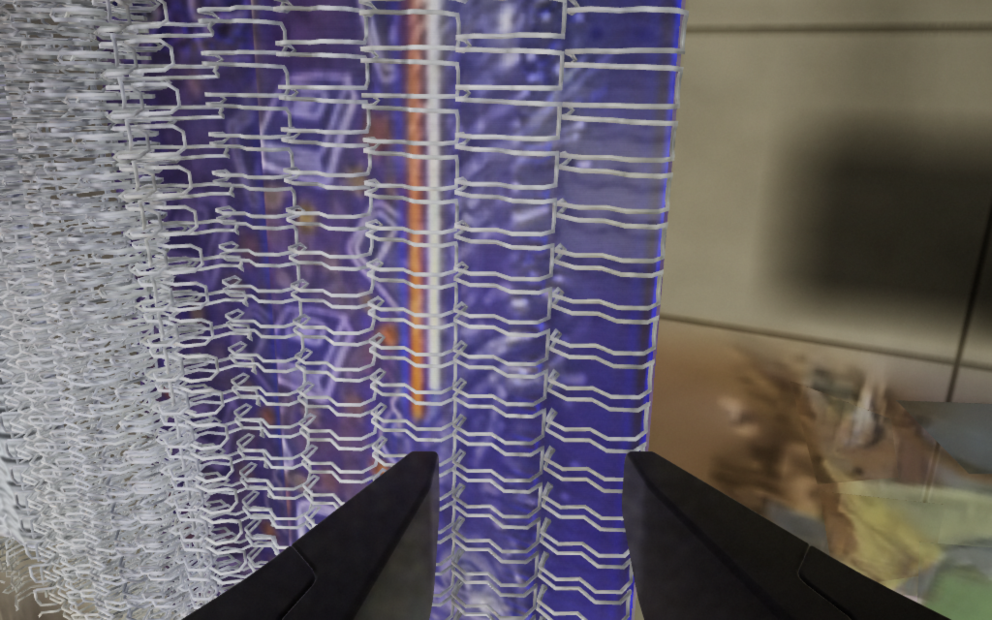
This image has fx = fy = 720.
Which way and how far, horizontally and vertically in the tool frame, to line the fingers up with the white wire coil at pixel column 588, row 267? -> Right 1.1 cm and up 2.8 cm.
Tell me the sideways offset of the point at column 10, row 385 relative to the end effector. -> Left 14.0 cm.
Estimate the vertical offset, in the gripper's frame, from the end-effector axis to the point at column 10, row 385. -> Down 2.1 cm.
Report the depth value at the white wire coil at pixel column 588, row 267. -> 12.5 cm.
